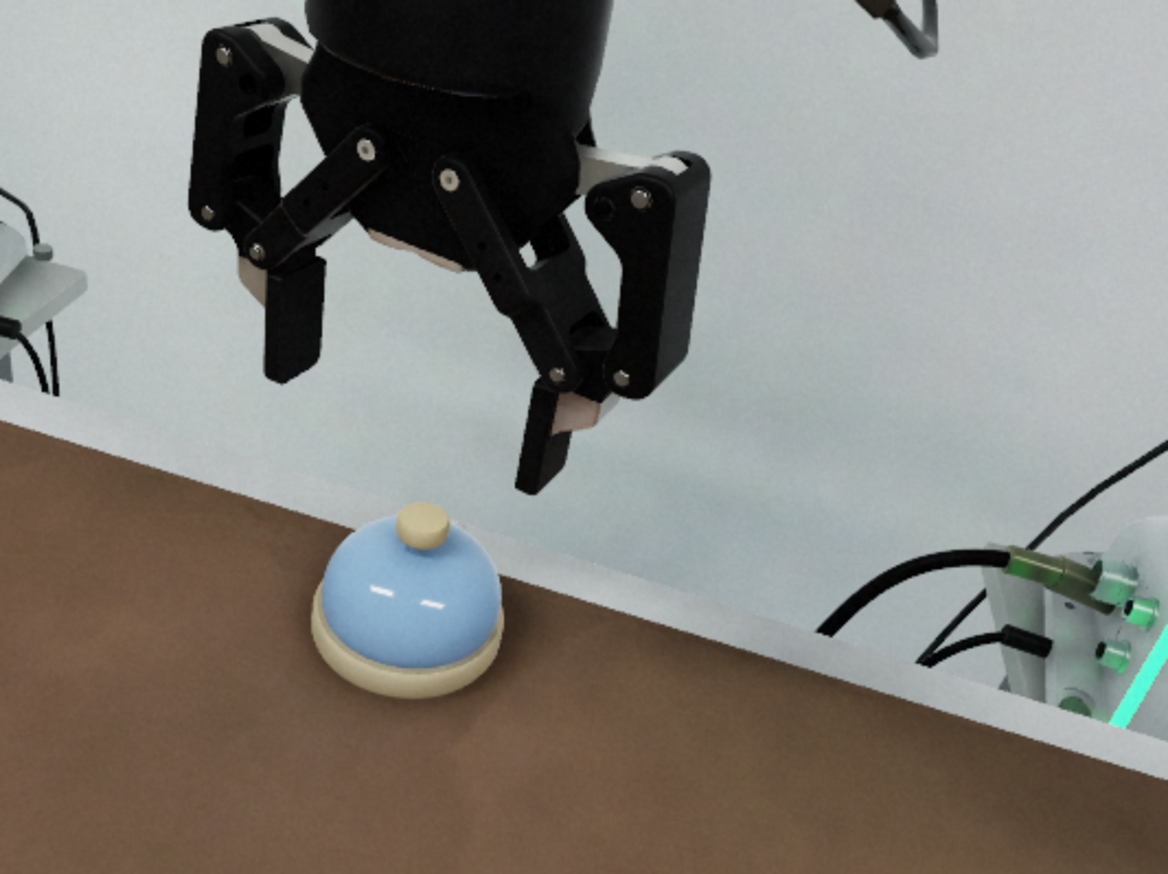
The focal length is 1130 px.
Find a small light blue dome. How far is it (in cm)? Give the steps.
Location: (402, 599)
Edge pixels: (320, 653), (495, 565)
Apparent span = √((495 - 320)² + (653 - 565)²) = 196 px
Actual span ≈ 6.4 cm
Distance from the camera = focal length · actual span / apparent span = 1130 · 6.4 / 196 = 36.9 cm
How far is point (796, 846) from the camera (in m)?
0.35
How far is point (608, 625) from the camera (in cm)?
41.4
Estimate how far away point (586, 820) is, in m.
0.34
